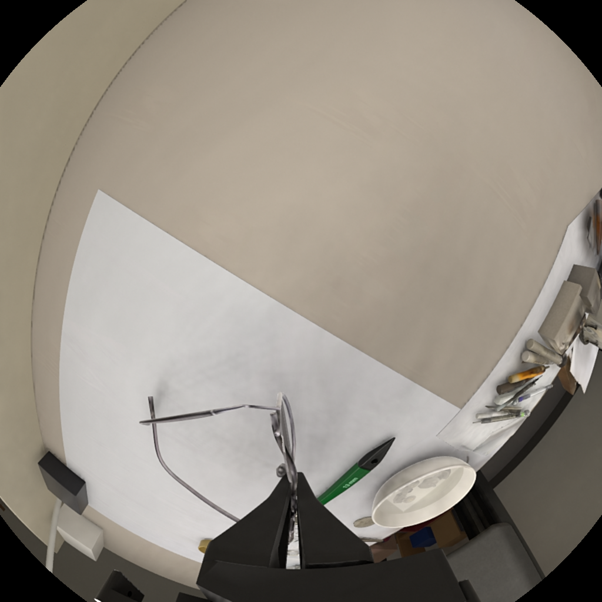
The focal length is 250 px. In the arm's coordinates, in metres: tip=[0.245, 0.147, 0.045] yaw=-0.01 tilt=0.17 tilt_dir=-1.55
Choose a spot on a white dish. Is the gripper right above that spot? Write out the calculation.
White dish: pixel (400, 504)
Going straight down, the gripper lands at: (295, 426)
Error right in the image ~ 0.102 m
Error up in the image ~ -0.115 m
Image right, in the arm's axes = (cos(yaw), sin(yaw)) = (cos(-0.01), sin(-0.01)) = (1.000, -0.010)
Image up, in the arm's axes = (-sin(yaw), cos(yaw)) = (0.010, 1.000)
Move = error right * image right + error up * image up = 0.102 * (1.000, -0.010) + (-0.115) * (0.010, 1.000) = (0.101, -0.116) m
Target = tip + move = (0.245, 0.147) + (0.101, -0.116) = (0.346, 0.031) m
Length of the move = sqrt(0.101**2 + (-0.116)**2) = 0.154 m
Lined up (within 0.02 m)? 0.154 >= 0.02, so no
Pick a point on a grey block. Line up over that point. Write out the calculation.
Grey block: pixel (585, 278)
Going straight down, the gripper lands at: (295, 426)
Error right in the image ~ 0.240 m
Error up in the image ~ 0.115 m
Image right, in the arm's axes = (cos(yaw), sin(yaw)) = (cos(-0.01), sin(-0.01)) = (1.000, -0.010)
Image up, in the arm's axes = (-sin(yaw), cos(yaw)) = (0.010, 1.000)
Move = error right * image right + error up * image up = 0.240 * (1.000, -0.010) + 0.115 * (0.010, 1.000) = (0.241, 0.113) m
Target = tip + move = (0.245, 0.147) + (0.241, 0.113) = (0.486, 0.260) m
Length of the move = sqrt(0.241**2 + 0.113**2) = 0.266 m
Lined up before moving (within 0.02 m)? 0.266 >= 0.02, so no
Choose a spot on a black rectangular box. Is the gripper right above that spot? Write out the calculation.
Black rectangular box: pixel (73, 477)
Going straight down, the gripper lands at: (295, 426)
Error right in the image ~ -0.321 m
Error up in the image ~ -0.166 m
Image right, in the arm's axes = (cos(yaw), sin(yaw)) = (cos(-0.01), sin(-0.01)) = (1.000, -0.010)
Image up, in the arm's axes = (-sin(yaw), cos(yaw)) = (0.010, 1.000)
Move = error right * image right + error up * image up = -0.321 * (1.000, -0.010) + (-0.166) * (0.010, 1.000) = (-0.323, -0.163) m
Target = tip + move = (0.245, 0.147) + (-0.323, -0.163) = (-0.078, -0.016) m
Length of the move = sqrt((-0.323)**2 + (-0.163)**2) = 0.362 m
Lined up (within 0.02 m)? 0.362 >= 0.02, so no
